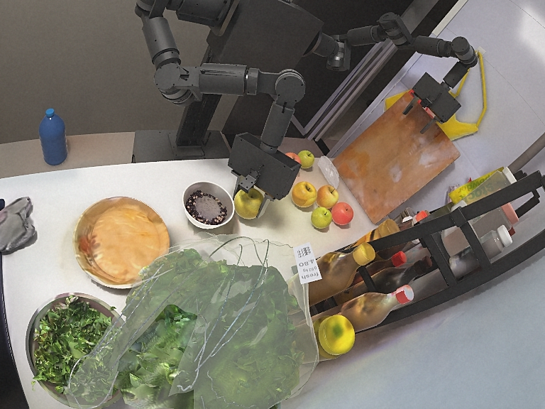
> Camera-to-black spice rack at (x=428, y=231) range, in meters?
0.356m
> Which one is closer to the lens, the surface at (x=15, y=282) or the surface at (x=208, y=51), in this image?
the surface at (x=15, y=282)
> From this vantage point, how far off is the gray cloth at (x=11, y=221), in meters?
0.312m
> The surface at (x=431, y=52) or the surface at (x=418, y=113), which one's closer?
the surface at (x=431, y=52)
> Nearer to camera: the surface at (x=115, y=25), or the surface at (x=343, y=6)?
the surface at (x=115, y=25)
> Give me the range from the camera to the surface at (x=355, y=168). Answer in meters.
0.974m
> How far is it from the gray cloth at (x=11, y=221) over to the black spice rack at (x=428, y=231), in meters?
0.760m
